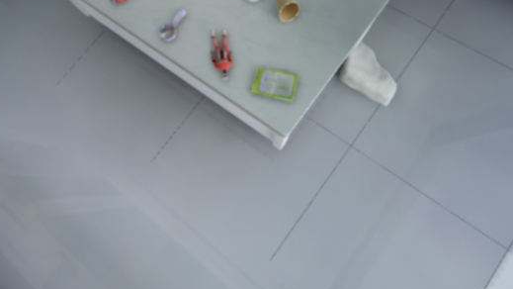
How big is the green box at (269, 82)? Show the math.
Actual size: about 14.0 cm
Endpoints: (254, 80), (295, 88)
Size in the image = sqrt((295 - 254)^2 + (88 - 80)^2) = 42 px
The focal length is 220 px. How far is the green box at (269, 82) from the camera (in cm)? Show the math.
Depth = focal length * actual size / size in the image = 220 * 14.0 / 42 = 73.3 cm
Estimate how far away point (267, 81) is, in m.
0.741
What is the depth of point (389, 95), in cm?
110.8
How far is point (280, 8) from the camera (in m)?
0.750
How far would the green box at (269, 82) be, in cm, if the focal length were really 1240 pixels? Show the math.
Depth = focal length * actual size / size in the image = 1240 * 14.0 / 42 = 413.3 cm
